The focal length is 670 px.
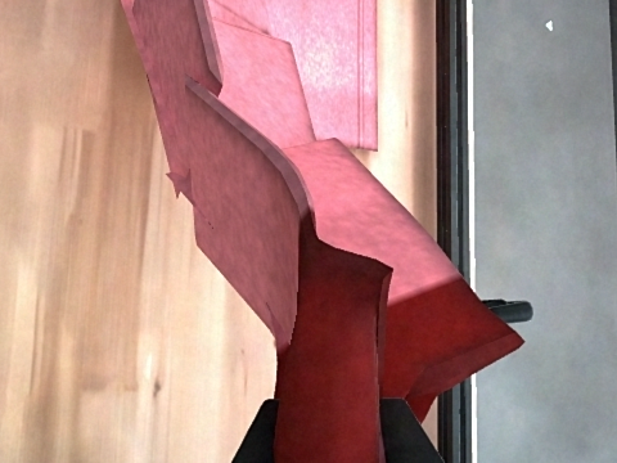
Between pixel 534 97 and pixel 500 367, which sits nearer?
pixel 500 367

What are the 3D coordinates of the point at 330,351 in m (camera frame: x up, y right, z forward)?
(-0.015, 0.003, 0.082)

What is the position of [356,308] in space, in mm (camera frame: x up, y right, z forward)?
(-10, 6, 87)

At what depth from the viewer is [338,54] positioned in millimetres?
540

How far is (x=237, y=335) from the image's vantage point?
47.5 cm

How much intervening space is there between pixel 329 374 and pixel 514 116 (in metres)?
1.799

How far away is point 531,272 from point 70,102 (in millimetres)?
1481

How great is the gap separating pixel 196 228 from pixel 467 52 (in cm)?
45.6

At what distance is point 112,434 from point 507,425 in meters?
1.375

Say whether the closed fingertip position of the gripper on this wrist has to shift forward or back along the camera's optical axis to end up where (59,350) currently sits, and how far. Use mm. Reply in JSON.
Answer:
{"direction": "forward", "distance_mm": 322}

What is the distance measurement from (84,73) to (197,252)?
0.142 metres

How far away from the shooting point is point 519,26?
71.66 inches

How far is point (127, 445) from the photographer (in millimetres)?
431

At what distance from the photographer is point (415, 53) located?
0.583m

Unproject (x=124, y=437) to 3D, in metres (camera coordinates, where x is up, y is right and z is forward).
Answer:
(-0.132, -0.118, 0.431)

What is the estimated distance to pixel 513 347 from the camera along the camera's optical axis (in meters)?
0.134

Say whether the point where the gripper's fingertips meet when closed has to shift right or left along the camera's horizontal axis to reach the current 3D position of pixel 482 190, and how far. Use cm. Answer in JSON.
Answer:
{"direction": "right", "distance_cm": 43.3}

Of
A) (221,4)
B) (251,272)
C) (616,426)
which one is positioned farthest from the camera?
(616,426)

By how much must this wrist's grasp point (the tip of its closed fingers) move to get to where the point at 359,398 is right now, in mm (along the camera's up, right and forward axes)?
(8, 3, -19)

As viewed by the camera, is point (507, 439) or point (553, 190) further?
point (553, 190)

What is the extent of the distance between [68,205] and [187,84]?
0.288 meters

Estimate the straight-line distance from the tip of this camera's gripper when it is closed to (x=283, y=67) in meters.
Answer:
0.191

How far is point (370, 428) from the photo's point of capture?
0.266 feet

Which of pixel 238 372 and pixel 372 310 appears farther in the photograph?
pixel 238 372

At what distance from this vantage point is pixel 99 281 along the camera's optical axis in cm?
43.7

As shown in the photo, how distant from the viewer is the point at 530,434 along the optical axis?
164.6 cm

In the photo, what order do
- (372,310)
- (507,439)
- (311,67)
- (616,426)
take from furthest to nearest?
(616,426) → (507,439) → (311,67) → (372,310)
